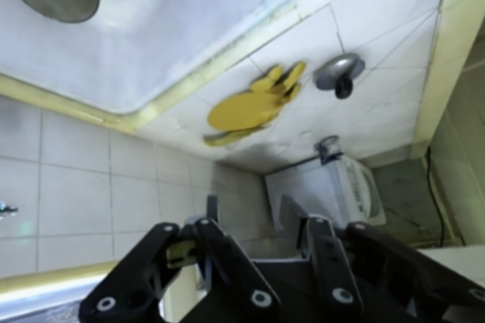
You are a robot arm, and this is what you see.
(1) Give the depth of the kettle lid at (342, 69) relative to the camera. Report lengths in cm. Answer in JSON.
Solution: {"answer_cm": 35.9}
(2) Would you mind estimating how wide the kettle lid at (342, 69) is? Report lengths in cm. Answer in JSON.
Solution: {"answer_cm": 5.3}
